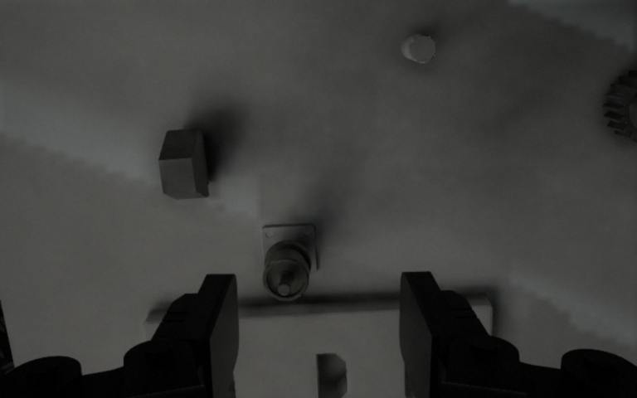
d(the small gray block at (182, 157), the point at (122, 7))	52 mm.
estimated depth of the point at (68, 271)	209 mm.
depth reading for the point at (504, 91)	192 mm.
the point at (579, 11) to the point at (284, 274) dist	119 mm.
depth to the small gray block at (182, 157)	172 mm.
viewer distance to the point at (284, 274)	180 mm.
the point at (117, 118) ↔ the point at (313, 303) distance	88 mm.
